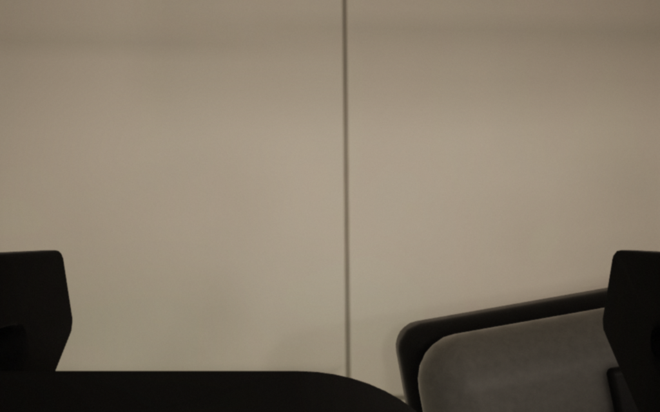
(1) How far back from the lens is the spot at pixel x=578, y=411 in centimeters? A rough figure will do. Just the number.
Solution: 47
(2) Is the spot at pixel x=435, y=373 more distant from the camera than 20 centimetres?
Solution: yes
(3) Does the spot at pixel x=626, y=360 or the spot at pixel x=228, y=385 sit farther from the camera?
Solution: spot at pixel x=626, y=360
(4) Farther one, the spot at pixel x=526, y=383 or the spot at pixel x=628, y=251?
Solution: spot at pixel x=526, y=383
(5) what is distance of the spot at pixel x=428, y=327 to the camera
Give it in centimeters. A rough figure will do. Just the number.
Solution: 57
(6) Compute the norm of the vector from the spot at pixel x=628, y=251 to the spot at pixel x=428, y=327. Give it in centimeters. A rough figure will do. Just the number.
Solution: 49
(7) how far apart the spot at pixel x=578, y=411 and the spot at pixel x=526, y=383
Give it in centimeters. A rough figure will do. Just the number.
Solution: 4
